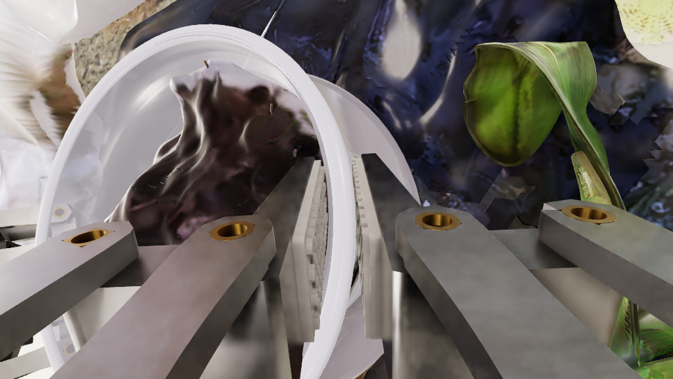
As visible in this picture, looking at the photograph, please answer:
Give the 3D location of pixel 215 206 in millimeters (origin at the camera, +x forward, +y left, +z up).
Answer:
(123, 44, -6)

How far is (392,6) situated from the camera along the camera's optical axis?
0.674 feet

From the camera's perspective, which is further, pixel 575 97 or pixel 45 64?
pixel 45 64

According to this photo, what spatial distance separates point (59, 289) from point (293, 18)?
266 millimetres

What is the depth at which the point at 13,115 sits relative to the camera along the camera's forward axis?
0.754 feet

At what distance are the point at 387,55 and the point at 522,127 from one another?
0.088 meters

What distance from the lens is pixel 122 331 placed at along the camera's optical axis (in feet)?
0.094

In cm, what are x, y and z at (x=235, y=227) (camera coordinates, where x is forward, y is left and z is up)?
(4.9, 1.4, -0.6)

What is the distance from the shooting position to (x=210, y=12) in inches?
11.03

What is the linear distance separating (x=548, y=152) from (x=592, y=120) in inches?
1.08

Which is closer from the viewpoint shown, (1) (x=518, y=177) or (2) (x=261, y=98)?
(2) (x=261, y=98)

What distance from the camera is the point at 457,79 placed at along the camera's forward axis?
21.1cm

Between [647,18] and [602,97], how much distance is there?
1.327 metres

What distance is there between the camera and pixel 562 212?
46 mm

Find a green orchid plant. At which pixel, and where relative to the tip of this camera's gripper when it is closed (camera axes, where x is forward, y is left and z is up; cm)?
(503,104), offset (6.3, -8.2, 4.4)

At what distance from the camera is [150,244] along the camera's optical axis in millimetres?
131

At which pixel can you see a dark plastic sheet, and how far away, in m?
(641, 91), 0.180 m

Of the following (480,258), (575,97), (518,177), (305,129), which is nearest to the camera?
(480,258)

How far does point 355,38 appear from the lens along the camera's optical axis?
0.219 meters
